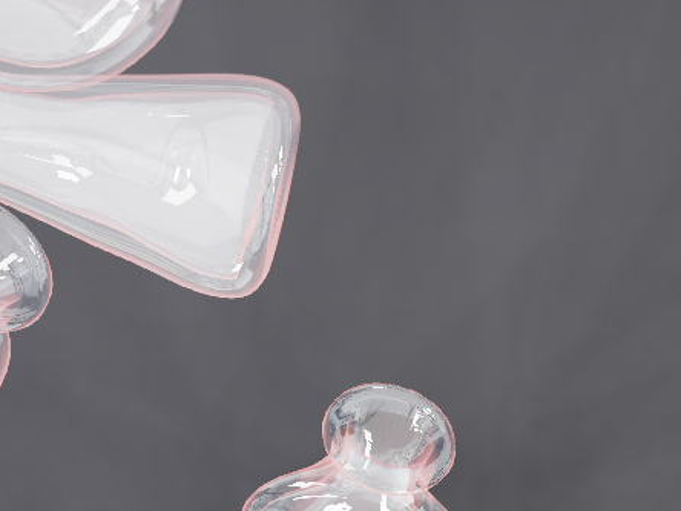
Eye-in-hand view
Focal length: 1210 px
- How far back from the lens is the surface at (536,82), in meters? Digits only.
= 0.081
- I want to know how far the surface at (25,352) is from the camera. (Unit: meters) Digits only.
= 0.099
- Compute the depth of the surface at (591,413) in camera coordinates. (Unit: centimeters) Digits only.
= 9.9
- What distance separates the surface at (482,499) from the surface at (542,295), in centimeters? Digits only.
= 2.4
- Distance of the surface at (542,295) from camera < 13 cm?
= yes
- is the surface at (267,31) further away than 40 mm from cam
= yes
